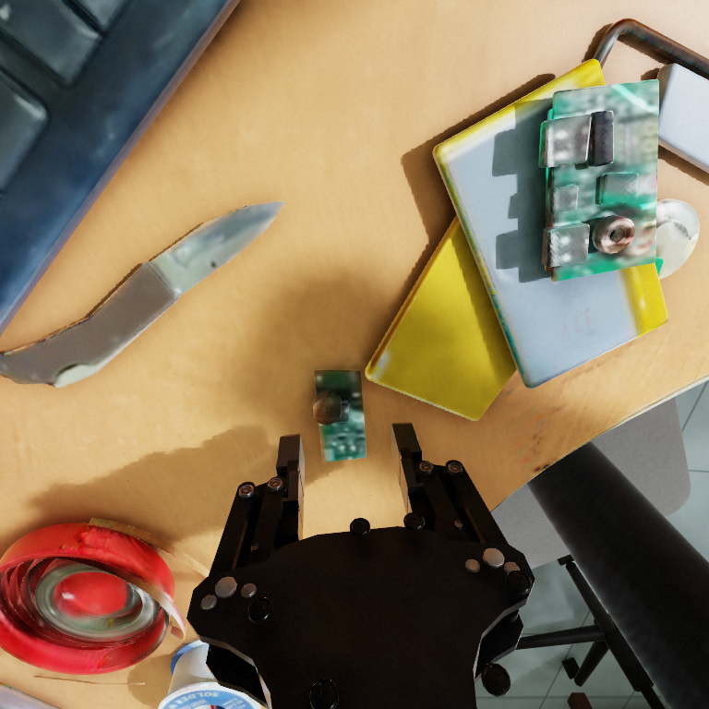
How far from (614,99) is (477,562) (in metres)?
0.142

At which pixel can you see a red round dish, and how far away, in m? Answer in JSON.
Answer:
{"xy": [53, 601], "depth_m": 0.219}

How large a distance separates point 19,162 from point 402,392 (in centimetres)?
15.3

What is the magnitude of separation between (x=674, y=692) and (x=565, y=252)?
1.712 feet

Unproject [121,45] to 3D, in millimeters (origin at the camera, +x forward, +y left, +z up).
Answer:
(125, 65, 87)

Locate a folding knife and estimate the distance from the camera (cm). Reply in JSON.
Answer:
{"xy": [101, 330], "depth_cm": 17.1}

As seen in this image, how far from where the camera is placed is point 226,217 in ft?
0.524

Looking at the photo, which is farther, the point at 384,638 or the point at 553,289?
the point at 553,289

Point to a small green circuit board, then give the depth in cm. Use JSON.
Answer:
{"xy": [349, 432], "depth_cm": 20.3}

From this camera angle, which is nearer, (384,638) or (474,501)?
(384,638)

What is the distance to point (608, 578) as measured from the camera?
0.534 m

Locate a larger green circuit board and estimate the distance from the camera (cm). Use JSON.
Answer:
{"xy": [609, 167], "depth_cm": 14.2}

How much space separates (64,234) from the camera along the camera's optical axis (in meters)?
0.153

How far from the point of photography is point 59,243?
0.508 ft

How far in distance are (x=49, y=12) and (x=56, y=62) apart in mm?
11

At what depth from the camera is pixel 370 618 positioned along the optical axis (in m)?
0.110

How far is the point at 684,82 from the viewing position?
151 millimetres

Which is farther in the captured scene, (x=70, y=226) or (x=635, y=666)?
(x=635, y=666)

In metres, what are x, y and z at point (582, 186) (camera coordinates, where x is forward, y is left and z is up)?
(0.145, -0.074, 0.055)

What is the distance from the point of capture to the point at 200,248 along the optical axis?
163 millimetres

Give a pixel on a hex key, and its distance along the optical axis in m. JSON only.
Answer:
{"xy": [686, 55], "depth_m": 0.150}

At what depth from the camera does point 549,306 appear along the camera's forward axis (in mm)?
169
